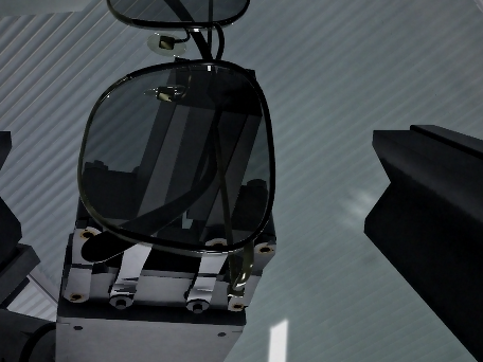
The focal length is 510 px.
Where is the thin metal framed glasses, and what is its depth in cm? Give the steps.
Pixel: (154, 132)
Endpoints: (80, 148), (274, 148)
Span in the image = 274 - 80 = 194 px
True span ≈ 4.8 cm
Distance = focal length × true span / span in the image = 510 × 4.8 / 194 = 12.6 cm
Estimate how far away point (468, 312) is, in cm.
6.6
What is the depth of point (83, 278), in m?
0.213
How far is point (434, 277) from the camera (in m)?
0.076
